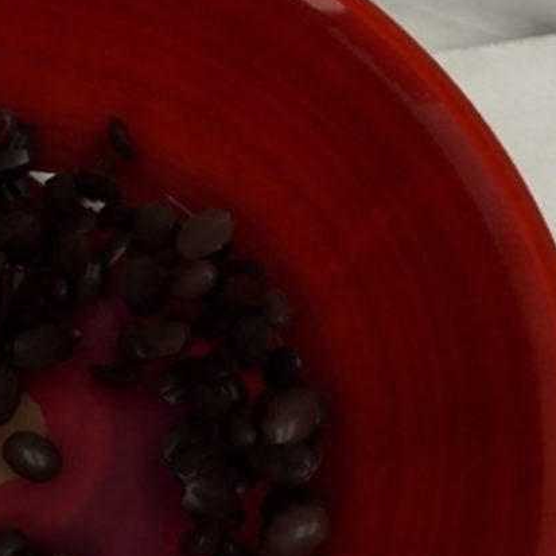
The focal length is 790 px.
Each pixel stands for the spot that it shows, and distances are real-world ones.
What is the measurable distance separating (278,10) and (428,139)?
3.5cm

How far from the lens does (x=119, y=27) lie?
143 mm

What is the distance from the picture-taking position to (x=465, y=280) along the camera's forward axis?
0.120 metres

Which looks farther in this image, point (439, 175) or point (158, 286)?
point (158, 286)

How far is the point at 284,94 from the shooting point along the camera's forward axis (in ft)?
0.459

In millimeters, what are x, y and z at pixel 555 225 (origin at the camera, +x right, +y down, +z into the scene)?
(69, -13, 192)

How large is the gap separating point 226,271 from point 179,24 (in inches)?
1.83

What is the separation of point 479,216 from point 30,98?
3.50 inches

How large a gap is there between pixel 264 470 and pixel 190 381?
2.3cm

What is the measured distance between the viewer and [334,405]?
0.143 meters

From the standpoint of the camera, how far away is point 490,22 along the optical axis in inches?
8.99

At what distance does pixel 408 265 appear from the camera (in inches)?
5.13

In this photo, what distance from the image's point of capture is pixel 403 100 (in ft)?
0.415

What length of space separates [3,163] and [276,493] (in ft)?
0.247

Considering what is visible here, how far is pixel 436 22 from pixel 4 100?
0.130 meters

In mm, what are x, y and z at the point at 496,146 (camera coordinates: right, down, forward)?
(34, -20, 119)

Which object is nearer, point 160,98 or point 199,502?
point 199,502

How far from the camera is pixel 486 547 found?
10.0cm

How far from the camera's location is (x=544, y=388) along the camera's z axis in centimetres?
10.4

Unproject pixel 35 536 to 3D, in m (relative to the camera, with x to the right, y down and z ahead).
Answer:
(-0.039, 0.042, 0.131)
